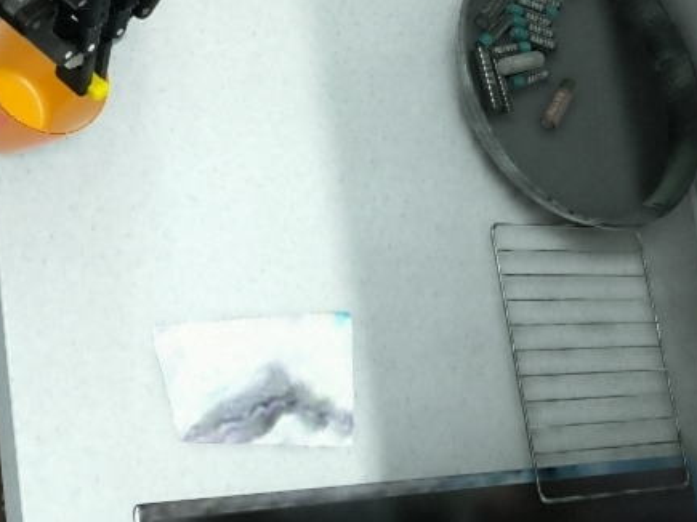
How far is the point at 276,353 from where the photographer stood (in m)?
1.004

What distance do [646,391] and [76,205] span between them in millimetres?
498

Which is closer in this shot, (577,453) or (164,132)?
(164,132)

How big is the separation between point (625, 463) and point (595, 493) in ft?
0.149

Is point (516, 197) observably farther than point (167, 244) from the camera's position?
Yes

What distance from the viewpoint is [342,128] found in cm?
109.2

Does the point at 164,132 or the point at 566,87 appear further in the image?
the point at 566,87

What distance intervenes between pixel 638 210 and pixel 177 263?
42.5 centimetres

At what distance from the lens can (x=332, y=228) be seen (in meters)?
1.062

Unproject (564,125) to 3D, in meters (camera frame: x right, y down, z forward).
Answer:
(0.178, -0.111, 1.212)

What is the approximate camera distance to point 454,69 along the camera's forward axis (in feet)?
3.834

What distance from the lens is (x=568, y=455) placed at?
3.694 feet

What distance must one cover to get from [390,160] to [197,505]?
31.2cm

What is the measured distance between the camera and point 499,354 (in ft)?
3.659

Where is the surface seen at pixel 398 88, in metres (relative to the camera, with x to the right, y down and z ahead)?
(0.038, -0.132, 1.132)

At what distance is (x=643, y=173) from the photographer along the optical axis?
1247 millimetres

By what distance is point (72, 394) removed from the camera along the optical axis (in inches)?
36.24
